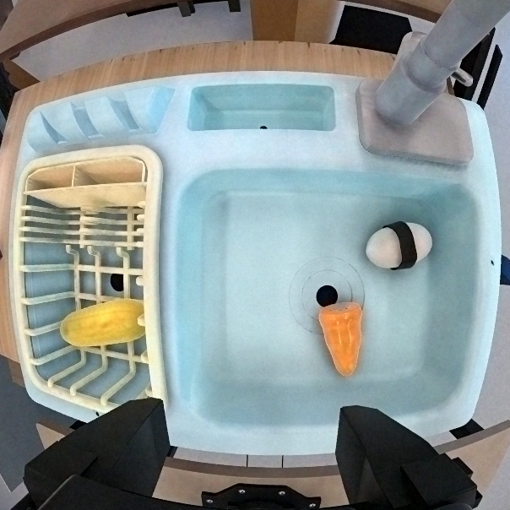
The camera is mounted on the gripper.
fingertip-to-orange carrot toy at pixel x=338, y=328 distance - 12 centimetres
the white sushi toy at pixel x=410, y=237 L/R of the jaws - Right
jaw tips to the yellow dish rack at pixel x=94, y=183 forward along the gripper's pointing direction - 10 centimetres
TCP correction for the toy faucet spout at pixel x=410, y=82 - 7 centimetres right, 14 centimetres up
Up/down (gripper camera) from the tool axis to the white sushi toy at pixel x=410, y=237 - Up
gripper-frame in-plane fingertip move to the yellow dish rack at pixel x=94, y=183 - 12 centimetres left, 11 centimetres up
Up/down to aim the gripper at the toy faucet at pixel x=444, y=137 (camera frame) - Up
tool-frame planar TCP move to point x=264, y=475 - 0 centimetres right, 22 centimetres down
